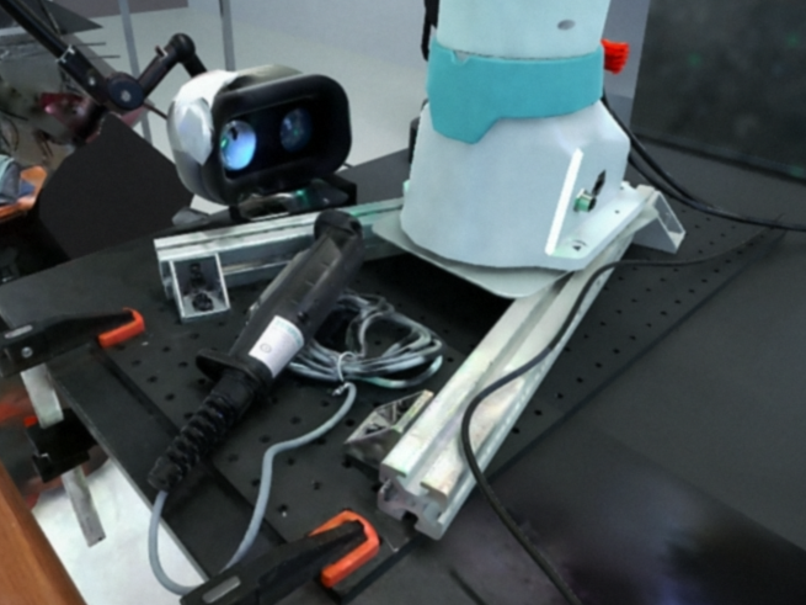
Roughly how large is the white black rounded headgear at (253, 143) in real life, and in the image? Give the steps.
True size ≈ 16.7 cm
Opposite edges: (172, 151), (351, 134)
Apparent size = √((351 − 172)² + (151 − 134)²) = 180 px
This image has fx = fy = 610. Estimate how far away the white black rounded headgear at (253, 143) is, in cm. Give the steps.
Distance from the camera = focal length × true size ÷ apparent size = 610 × 16.7 ÷ 180 = 56.6 cm
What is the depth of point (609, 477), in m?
0.379
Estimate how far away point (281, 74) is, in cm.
59.2
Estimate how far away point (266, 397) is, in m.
0.422
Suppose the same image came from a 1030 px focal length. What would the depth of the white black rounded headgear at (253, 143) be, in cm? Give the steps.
Distance from the camera = focal length × true size ÷ apparent size = 1030 × 16.7 ÷ 180 = 95.6 cm
